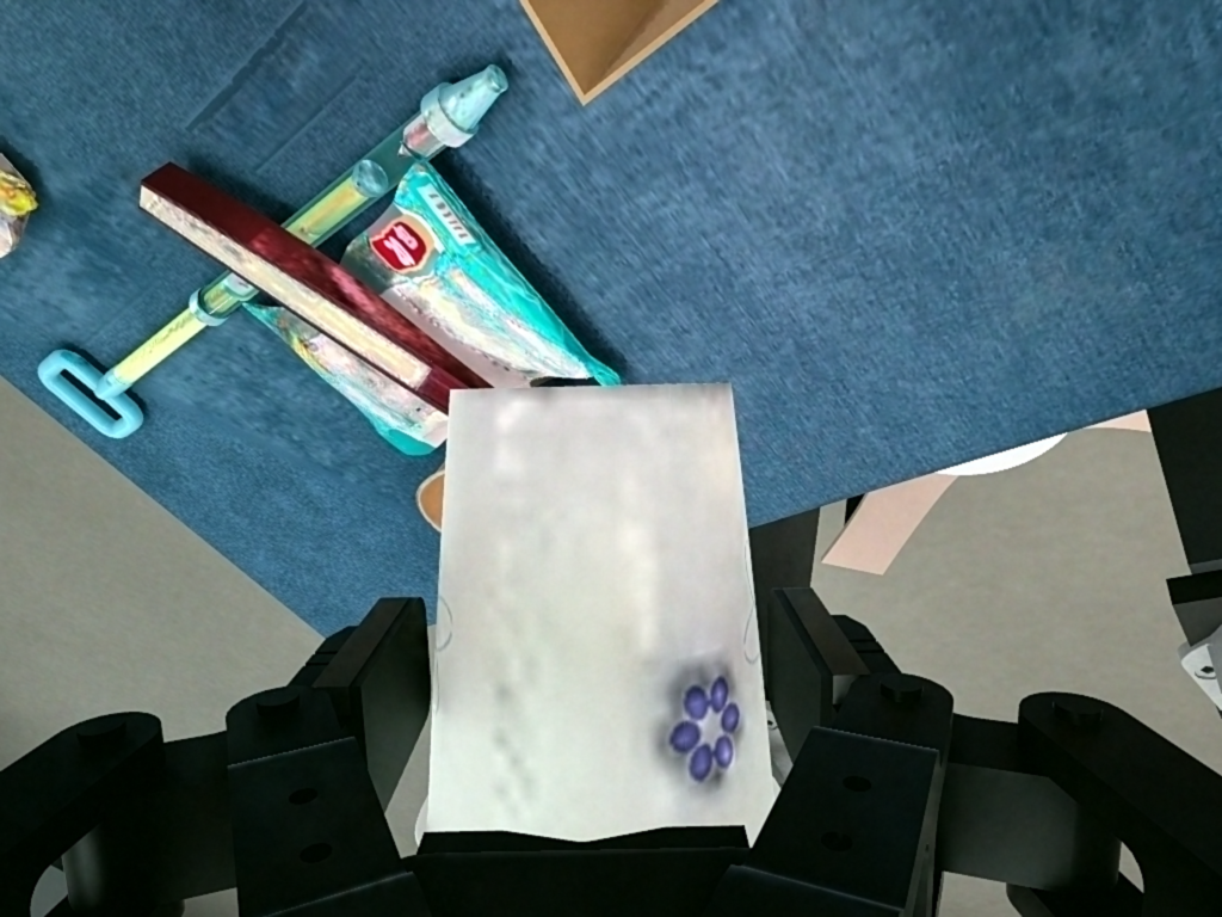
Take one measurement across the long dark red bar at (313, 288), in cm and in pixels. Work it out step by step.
True span ≈ 4.1 cm
Endpoints: (296, 315), (332, 261)
Span in pixels = √((332 - 296)² + (315 - 261)²) = 65 px
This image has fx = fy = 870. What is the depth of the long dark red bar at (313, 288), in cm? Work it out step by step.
Depth = focal length × true span / span in pixels = 870 × 4.1 / 65 = 54.9 cm
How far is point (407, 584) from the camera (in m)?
0.82
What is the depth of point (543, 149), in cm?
48.7
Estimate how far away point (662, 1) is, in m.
0.22
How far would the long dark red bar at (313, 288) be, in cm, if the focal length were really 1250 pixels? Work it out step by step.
Depth = focal length × true span / span in pixels = 1250 × 4.1 / 65 = 78.8 cm
